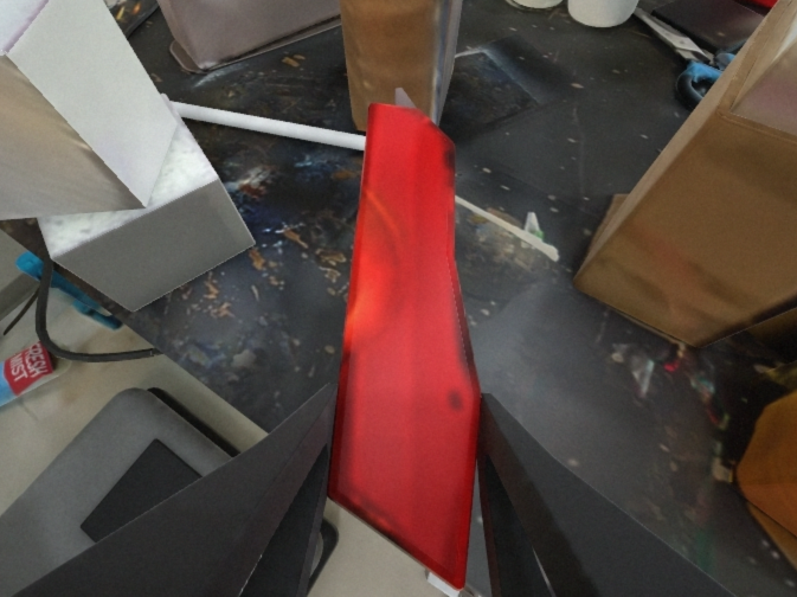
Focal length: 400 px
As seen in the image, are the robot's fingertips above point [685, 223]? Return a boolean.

false

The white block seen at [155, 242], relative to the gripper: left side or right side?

left

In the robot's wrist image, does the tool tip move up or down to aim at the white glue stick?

up

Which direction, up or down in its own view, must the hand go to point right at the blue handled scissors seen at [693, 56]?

up

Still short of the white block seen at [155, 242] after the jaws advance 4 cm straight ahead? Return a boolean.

true

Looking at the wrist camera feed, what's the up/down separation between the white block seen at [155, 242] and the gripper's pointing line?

up 0.6 cm

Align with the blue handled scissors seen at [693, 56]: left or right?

right

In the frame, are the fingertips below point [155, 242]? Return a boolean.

true

